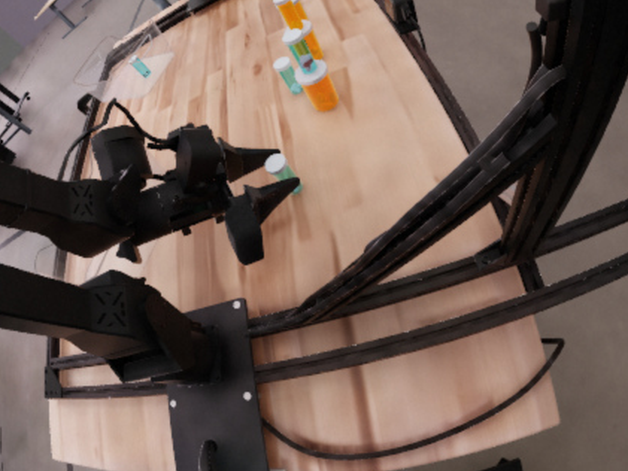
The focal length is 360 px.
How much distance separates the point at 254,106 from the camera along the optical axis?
1.825 feet

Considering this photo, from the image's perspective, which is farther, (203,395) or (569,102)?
(203,395)

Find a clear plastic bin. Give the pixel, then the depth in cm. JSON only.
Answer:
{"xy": [124, 70], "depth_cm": 63.0}

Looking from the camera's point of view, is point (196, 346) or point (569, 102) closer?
point (569, 102)

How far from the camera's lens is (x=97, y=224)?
0.263 m

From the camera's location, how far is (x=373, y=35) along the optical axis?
53.0 centimetres

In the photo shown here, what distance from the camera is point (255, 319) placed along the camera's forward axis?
390 mm

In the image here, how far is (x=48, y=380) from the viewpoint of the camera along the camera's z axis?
47.3cm

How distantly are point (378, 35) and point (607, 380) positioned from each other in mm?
1179

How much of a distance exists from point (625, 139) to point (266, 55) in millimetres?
1425

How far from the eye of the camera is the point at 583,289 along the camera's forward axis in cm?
27.8

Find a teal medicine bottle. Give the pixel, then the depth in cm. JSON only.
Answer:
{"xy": [302, 46], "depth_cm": 40.1}

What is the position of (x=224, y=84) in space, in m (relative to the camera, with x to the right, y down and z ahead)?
(-0.164, -0.282, 0.614)

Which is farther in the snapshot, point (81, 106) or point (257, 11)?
point (81, 106)

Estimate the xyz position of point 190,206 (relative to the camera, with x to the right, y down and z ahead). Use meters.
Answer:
(-0.130, -0.031, 0.363)

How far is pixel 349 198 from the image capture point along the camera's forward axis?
0.429 m

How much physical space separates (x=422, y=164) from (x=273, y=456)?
37.6 cm

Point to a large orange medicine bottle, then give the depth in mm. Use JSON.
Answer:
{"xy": [322, 93], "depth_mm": 462}

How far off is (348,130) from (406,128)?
7.9 cm

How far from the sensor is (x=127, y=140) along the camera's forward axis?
0.350 meters
